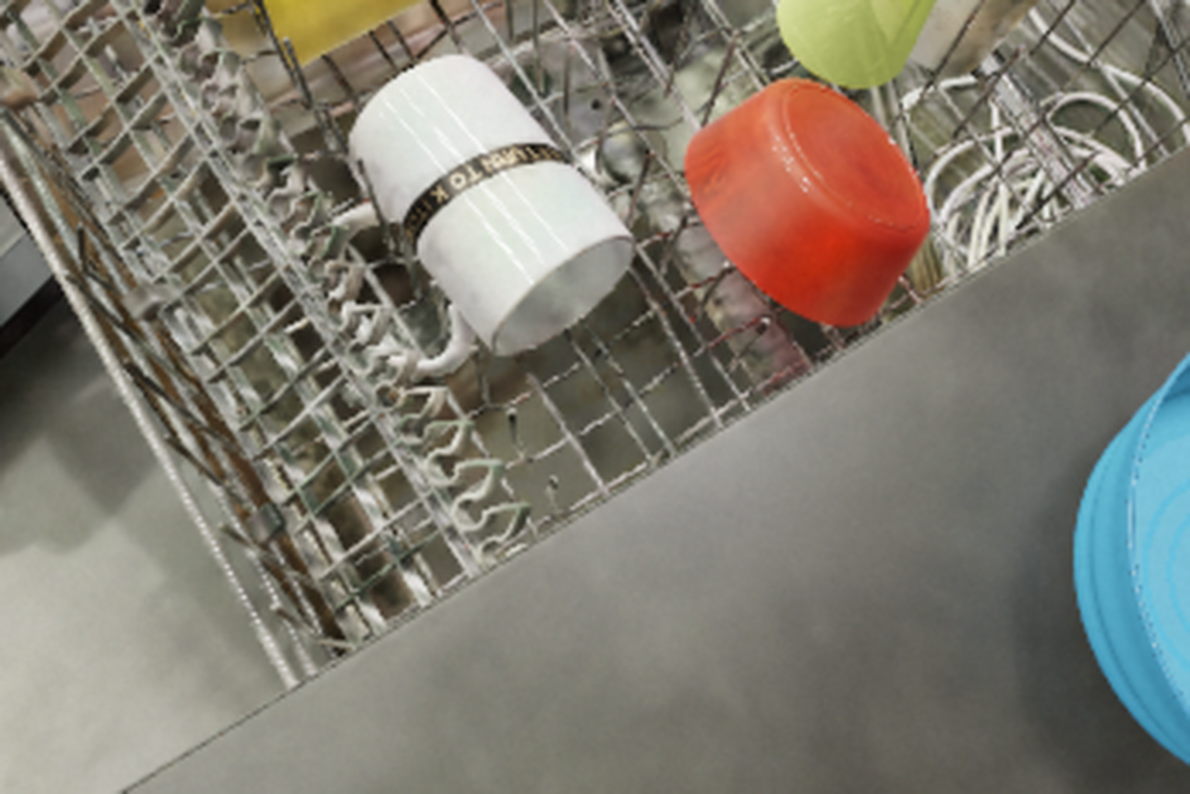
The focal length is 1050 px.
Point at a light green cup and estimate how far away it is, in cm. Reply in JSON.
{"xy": [832, 22], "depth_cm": 52.4}
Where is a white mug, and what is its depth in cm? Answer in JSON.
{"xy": [453, 165], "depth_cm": 45.6}
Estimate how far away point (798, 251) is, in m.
0.446
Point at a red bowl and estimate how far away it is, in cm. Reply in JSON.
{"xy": [829, 227], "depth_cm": 44.0}
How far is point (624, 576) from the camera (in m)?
0.244
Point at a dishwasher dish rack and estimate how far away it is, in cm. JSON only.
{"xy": [651, 128], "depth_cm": 56.7}
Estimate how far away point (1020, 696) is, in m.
0.253
